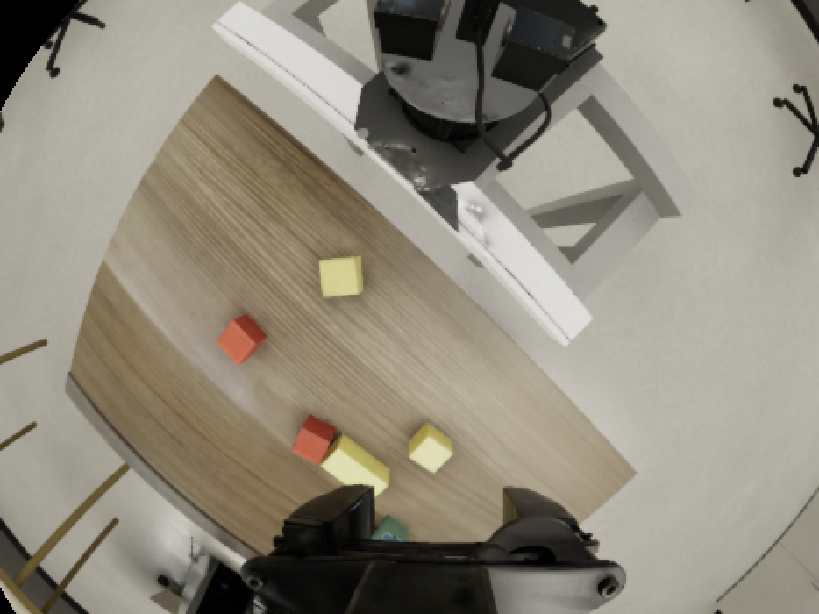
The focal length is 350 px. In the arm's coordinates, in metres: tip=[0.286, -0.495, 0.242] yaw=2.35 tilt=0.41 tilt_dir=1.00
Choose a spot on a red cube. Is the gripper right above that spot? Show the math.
Red cube: at (307, 437)
Going straight down, the gripper lands at: (424, 372)
Error right in the image ≈ -0.104 m
Error up in the image ≈ -0.049 m
Image right, in the arm's axes = (cos(yaw), sin(yaw)) = (cos(2.35), sin(2.35)) = (-0.703, 0.711)
Image up, in the arm's axes = (-sin(yaw), cos(yaw)) = (-0.711, -0.703)
Move = error right × image right + error up × image up = -0.104 × (-0.703, 0.711) + (-0.049) × (-0.711, -0.703) = (0.108, -0.039) m
Goal = tip + move = (0.286, -0.495) + (0.108, -0.039) = (0.394, -0.534) m
Length of the move = √(0.108² + (-0.039)²) = 0.115 m
Lined up (within 0.02 m)? 0.115 ≥ 0.02, so no
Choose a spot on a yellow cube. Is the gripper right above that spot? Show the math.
Yellow cube: at (434, 448)
Going straight down, the gripper lands at: (424, 372)
Error right in the image ≈ 0.006 m
Error up in the image ≈ -0.061 m
Image right, in the arm's axes = (cos(yaw), sin(yaw)) = (cos(2.35), sin(2.35)) = (-0.703, 0.711)
Image up, in the arm's axes = (-sin(yaw), cos(yaw)) = (-0.711, -0.703)
Move = error right × image right + error up × image up = 0.006 × (-0.703, 0.711) + (-0.061) × (-0.711, -0.703) = (0.039, 0.047) m
Goal = tip + move = (0.286, -0.495) + (0.039, 0.047) = (0.325, -0.448) m
Length of the move = √(0.039² + 0.047²) = 0.061 m
Lined up (within 0.02 m)? 0.061 ≥ 0.02, so no
